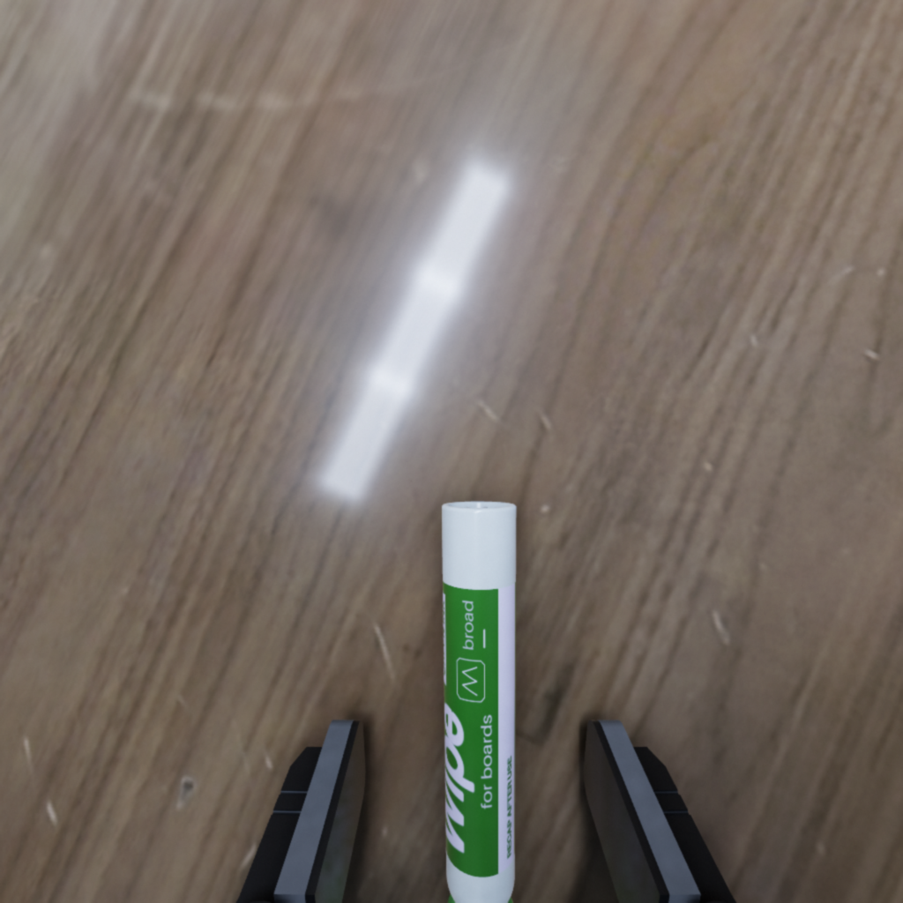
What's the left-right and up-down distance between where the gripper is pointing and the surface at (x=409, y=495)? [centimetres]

1.7 centimeters left, then 5.7 centimeters up

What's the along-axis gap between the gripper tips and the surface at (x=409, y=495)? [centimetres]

2.7 centimeters

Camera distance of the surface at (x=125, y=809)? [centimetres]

12.0 centimeters

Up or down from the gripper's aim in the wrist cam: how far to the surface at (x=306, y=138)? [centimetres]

15.0 centimeters up

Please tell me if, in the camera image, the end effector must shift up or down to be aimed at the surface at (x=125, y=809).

Down

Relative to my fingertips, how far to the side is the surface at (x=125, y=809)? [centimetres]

9.1 centimeters left

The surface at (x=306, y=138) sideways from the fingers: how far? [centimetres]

4.5 centimeters left

